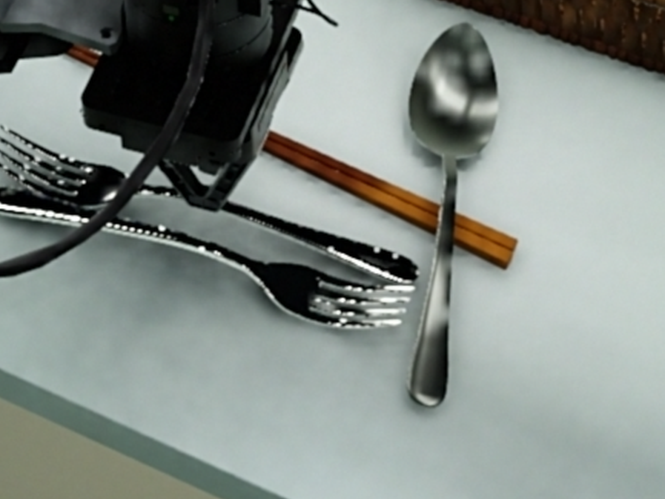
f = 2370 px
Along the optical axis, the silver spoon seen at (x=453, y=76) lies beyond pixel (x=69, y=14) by fifteen centimetres.
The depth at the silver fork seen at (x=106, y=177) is one hundred four centimetres.
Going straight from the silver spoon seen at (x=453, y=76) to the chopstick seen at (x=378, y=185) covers seven centimetres.
